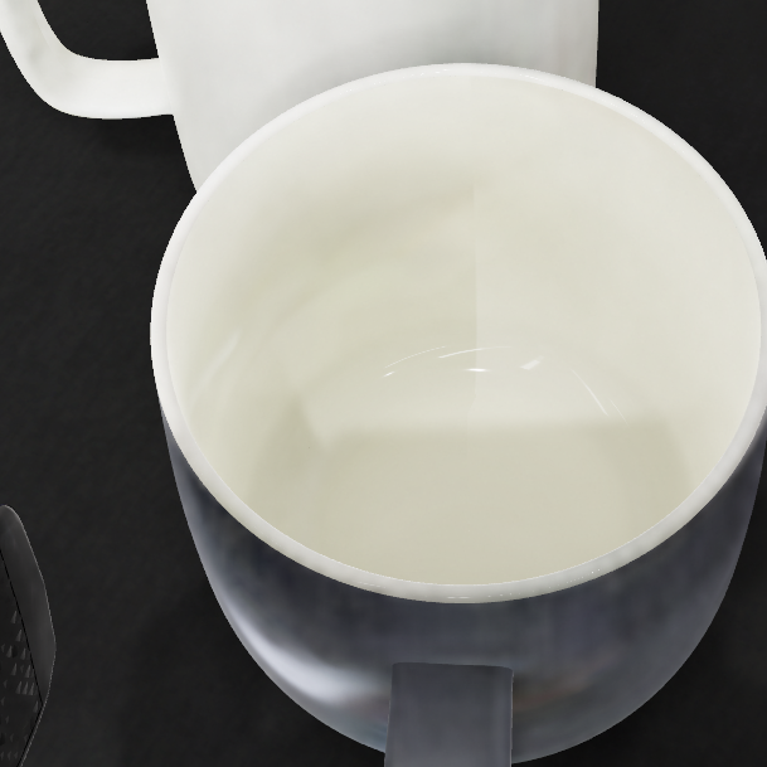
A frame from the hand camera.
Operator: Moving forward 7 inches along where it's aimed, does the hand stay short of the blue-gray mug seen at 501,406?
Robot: no
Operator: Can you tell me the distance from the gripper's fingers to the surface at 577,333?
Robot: 104 millimetres
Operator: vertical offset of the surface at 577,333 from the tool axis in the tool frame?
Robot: down: 16 millimetres
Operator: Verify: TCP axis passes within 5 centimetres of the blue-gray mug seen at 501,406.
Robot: yes
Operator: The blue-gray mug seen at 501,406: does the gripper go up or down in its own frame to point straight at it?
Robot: down
